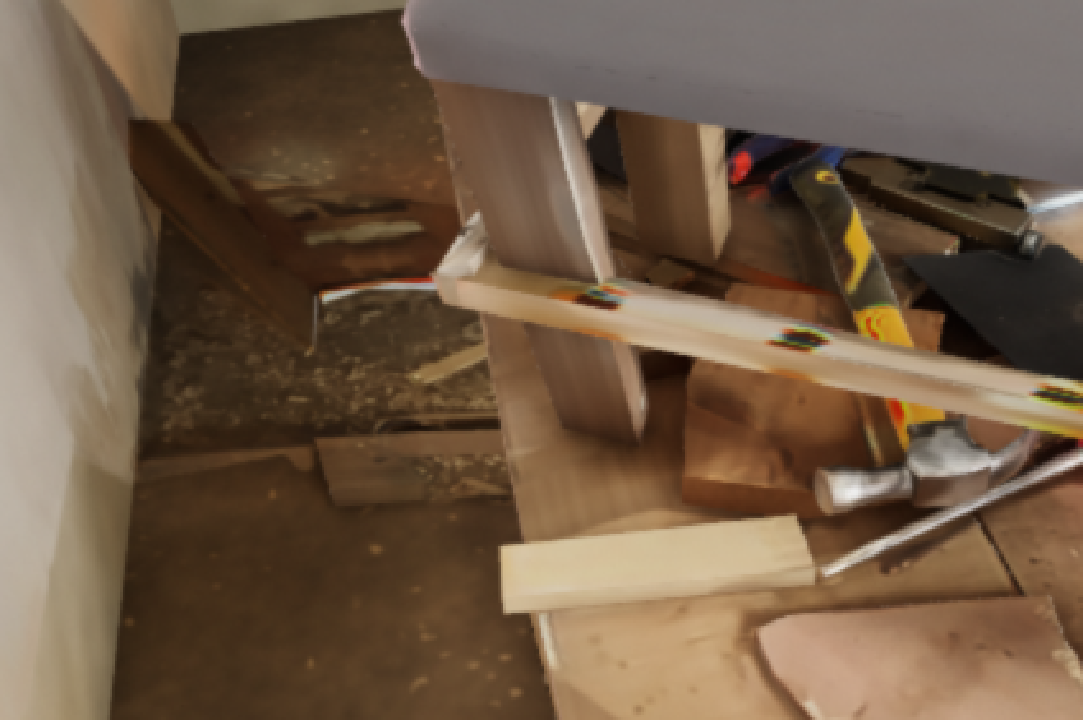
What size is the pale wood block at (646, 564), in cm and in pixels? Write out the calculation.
Actual size ≈ 14.8 cm
Edges: (500, 578), (809, 549)
Size in pixels = √((809 - 500)² + (578 - 549)²) = 310 px
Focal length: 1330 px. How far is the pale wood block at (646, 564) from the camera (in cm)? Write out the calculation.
Distance = focal length · actual size / size in pixels = 1330 · 14.8 / 310 = 63.5 cm
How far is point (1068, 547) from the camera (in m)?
0.660
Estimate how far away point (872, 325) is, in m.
0.722
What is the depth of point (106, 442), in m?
1.895
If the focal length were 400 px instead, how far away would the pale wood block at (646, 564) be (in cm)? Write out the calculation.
Distance = focal length · actual size / size in pixels = 400 · 14.8 / 310 = 19.1 cm
